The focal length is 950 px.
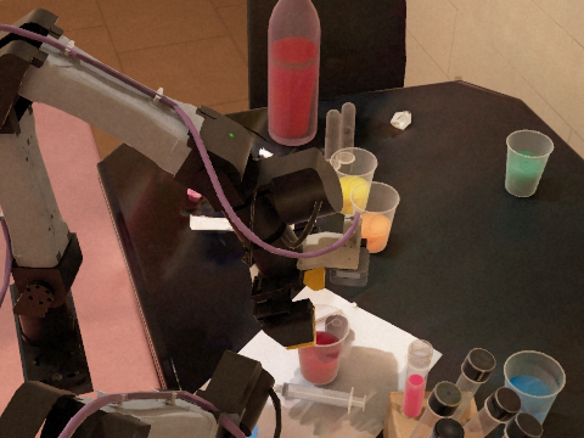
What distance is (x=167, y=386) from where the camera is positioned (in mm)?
1199

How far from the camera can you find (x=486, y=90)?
1706mm

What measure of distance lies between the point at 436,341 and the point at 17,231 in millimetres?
552

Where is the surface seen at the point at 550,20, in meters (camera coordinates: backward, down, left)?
(-1.824, -0.379, -0.492)

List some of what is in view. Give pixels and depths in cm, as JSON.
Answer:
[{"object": "white wrapper", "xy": [203, 224], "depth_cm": 141.5}, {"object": "red bottle", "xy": [290, 105], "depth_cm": 151.3}]

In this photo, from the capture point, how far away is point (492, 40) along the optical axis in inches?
80.90

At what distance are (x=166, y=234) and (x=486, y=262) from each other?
467 millimetres

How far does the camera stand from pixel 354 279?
105.4 cm

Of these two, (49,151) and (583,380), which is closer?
(583,380)

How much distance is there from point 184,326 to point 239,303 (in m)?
0.084

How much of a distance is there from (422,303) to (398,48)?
905mm

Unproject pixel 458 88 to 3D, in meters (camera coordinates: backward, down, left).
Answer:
(-1.711, -0.234, -0.297)

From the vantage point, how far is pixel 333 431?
1140 mm

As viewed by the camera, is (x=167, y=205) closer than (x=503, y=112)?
Yes

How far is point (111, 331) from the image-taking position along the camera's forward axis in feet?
5.295

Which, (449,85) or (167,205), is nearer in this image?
(167,205)

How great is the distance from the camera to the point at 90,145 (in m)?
2.004

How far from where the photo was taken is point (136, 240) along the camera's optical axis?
1393 millimetres
